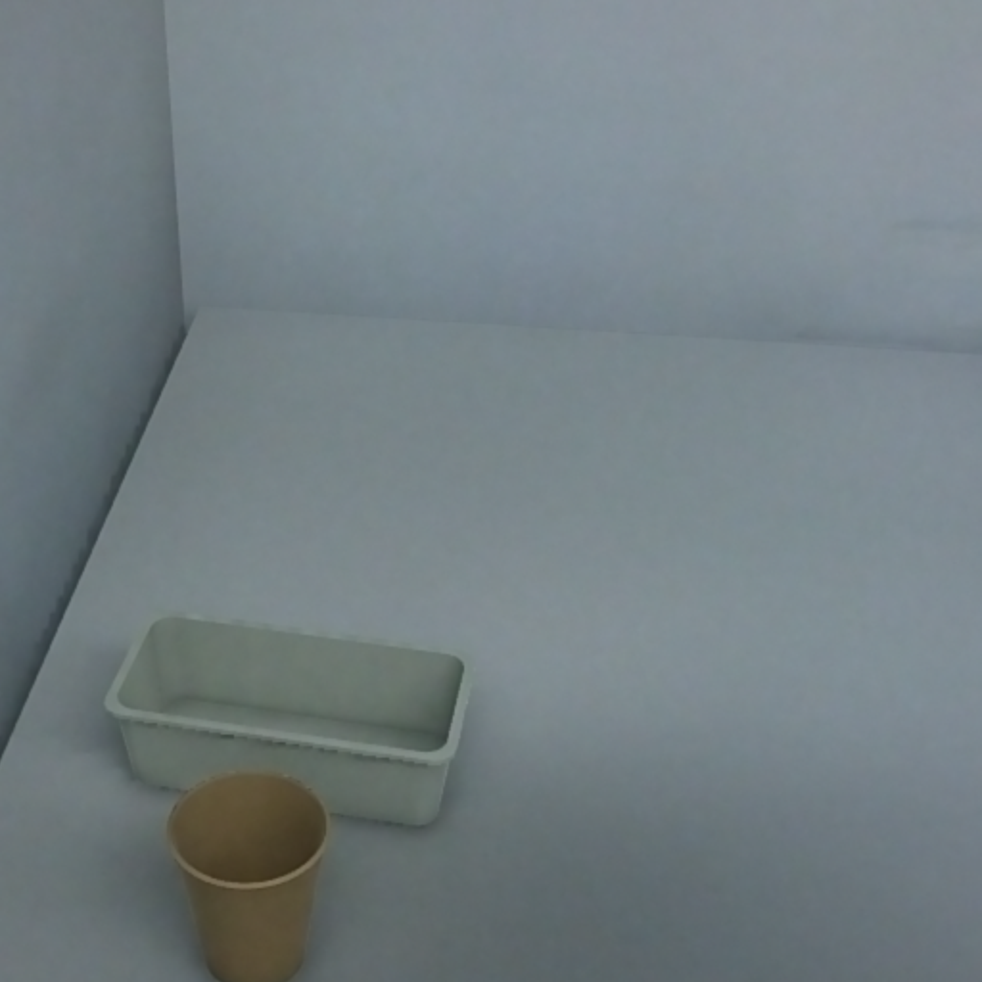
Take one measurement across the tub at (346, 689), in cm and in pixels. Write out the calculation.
Physical size: about 19.4 cm
Edges: (111, 687), (458, 740)
Size in pixels = sqrt((458 - 111)^2 + (740 - 687)^2) = 351 px
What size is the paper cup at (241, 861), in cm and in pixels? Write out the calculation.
Physical size: about 10.6 cm
Edges: (217, 980), (260, 771)
Size in pixels = sqrt((260 - 217)^2 + (980 - 771)^2) = 213 px
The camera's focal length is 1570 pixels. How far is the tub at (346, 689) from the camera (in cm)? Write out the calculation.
Depth = focal length * physical size / size in pixels = 1570 * 19.4 / 351 = 86.8 cm
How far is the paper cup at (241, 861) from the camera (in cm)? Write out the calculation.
Depth = focal length * physical size / size in pixels = 1570 * 10.6 / 213 = 78.1 cm
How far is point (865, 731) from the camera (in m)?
0.93
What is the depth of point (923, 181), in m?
1.21
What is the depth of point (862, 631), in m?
1.00
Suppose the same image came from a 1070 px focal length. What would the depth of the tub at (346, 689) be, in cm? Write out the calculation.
Depth = focal length * physical size / size in pixels = 1070 * 19.4 / 351 = 59.1 cm
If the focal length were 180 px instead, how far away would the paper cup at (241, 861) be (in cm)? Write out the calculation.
Depth = focal length * physical size / size in pixels = 180 * 10.6 / 213 = 9.0 cm
